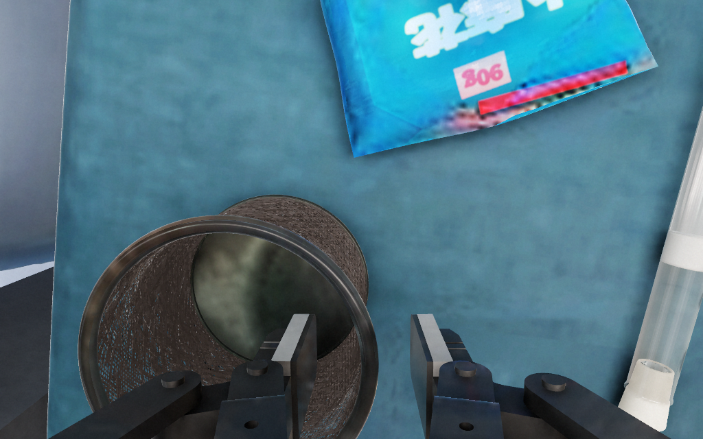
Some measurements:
1. Check the wrist cam and decide if the hand goes up or down to aim at pixel [317, 31]. Return JSON.
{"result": "up"}
2. Check the wrist cam and decide if the hand goes up or down to aim at pixel [77, 129]. Return JSON.
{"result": "up"}
3. how do i move the hand so it points straight at pixel [563, 267], left/right and up/down
In m, please. Return JSON. Positive means right and down.
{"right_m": 0.092, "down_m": -0.008}
4. Let me know the depth of pixel [77, 129]. In m, please. Return JSON.
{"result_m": 0.217}
5. how far do I still have to push forward to be even with pixel [563, 267]
In m, please. Return JSON.
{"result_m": 0.074}
6. how far do the fingers have to go forward to get to pixel [317, 31]
In m, please. Return JSON.
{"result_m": 0.073}
7. sideways offset pixel [77, 129] vs gripper
In m, please. Return JSON. Positive means right.
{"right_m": -0.132}
